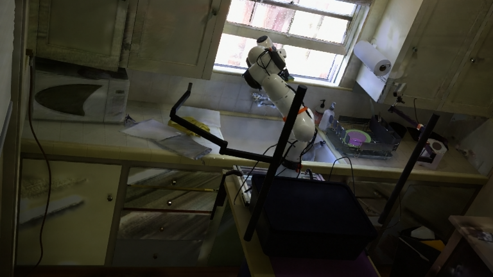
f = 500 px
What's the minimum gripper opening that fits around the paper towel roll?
0.11 m.
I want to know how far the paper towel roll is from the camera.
2.96 m.
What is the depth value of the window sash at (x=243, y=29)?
3.00 m.
